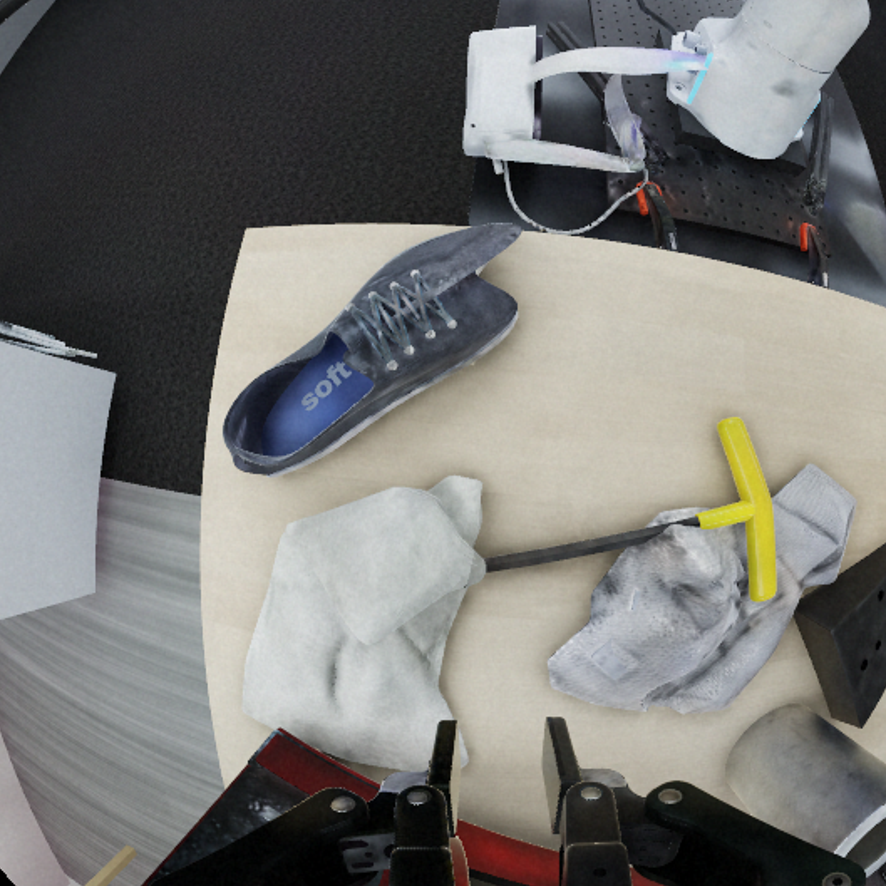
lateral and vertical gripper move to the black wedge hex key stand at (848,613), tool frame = 26.7 cm right; 2.8 cm down.
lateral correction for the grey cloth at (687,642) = Right.
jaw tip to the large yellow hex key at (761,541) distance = 23.1 cm.
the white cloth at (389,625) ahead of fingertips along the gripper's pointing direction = 8.4 cm.
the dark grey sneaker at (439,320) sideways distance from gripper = 3.3 cm left.
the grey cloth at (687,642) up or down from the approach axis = Down.
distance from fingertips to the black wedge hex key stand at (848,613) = 29.7 cm.
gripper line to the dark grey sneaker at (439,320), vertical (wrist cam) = 17.5 cm up.
